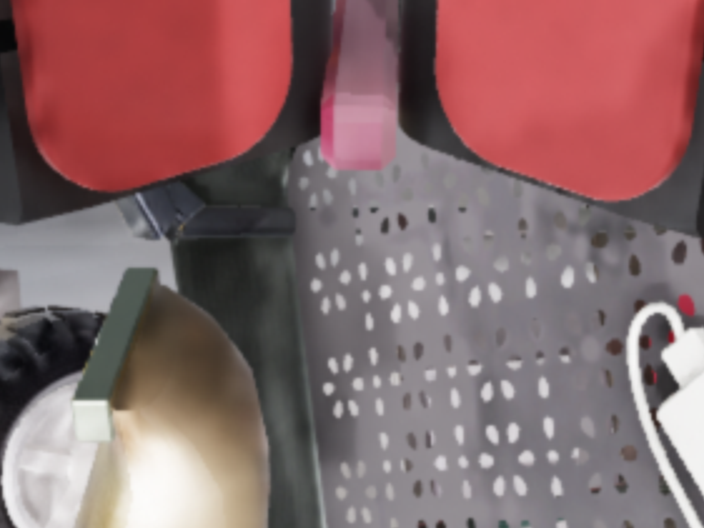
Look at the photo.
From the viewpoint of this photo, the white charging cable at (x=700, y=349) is 0.37 m away.
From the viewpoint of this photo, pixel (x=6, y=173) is 0.12 m away.
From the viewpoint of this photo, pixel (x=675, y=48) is 0.11 m away.
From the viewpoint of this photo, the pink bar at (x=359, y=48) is 0.14 m away.
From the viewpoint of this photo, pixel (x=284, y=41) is 0.13 m away.
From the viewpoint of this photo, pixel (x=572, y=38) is 0.12 m away.
